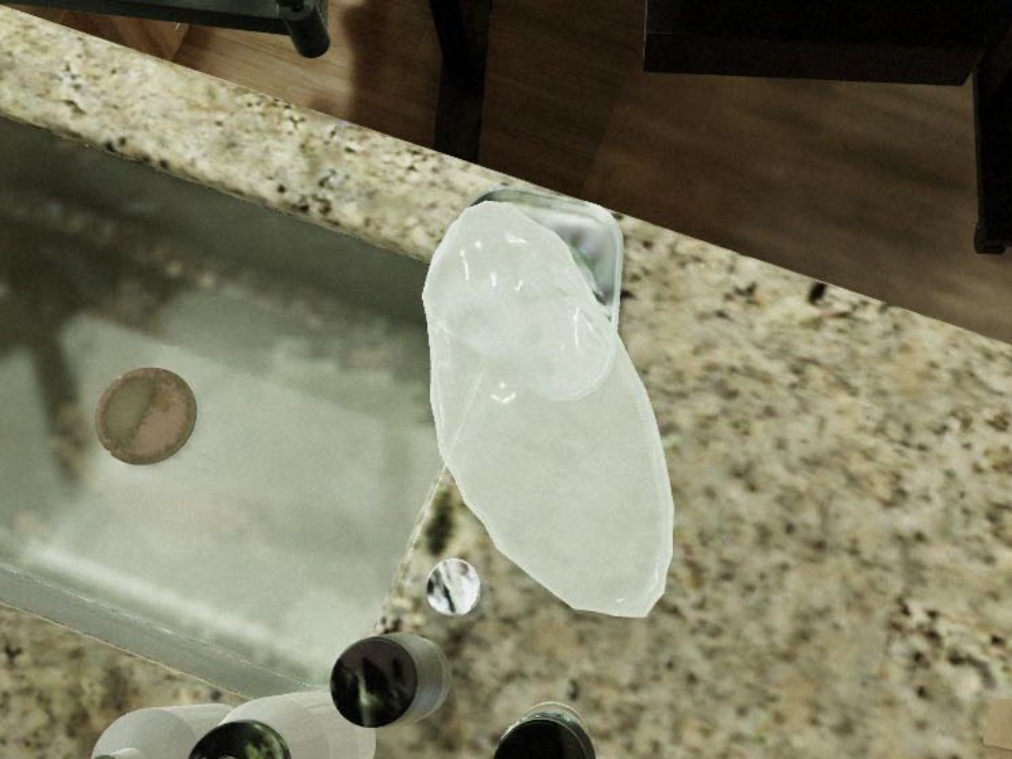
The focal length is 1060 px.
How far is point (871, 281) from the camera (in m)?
1.925
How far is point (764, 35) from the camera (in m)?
1.402
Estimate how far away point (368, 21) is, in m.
2.061
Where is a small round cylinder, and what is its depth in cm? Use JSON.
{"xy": [455, 585], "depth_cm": 84.2}
